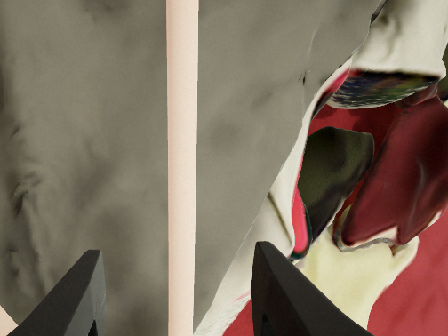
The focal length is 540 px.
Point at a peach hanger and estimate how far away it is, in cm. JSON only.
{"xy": [180, 127], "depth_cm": 15.3}
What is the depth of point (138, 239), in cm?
30.3
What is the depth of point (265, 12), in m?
0.32
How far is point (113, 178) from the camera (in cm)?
29.2
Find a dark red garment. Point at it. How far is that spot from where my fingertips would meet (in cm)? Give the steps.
Where the fingertips would meet: at (177, 268), depth ≈ 11.6 cm
Dark red garment: at (418, 201), depth ≈ 59.0 cm
Forward = object depth - fingertip depth = 59.0 - 11.6 = 47.4 cm
Right of the fingertips ≈ 27.1 cm
Down from the fingertips ≈ -1.6 cm
Total distance = √(forward² + right² + down²) = √(47.4² + 27.1² + (-1.6)²) = 54.6 cm
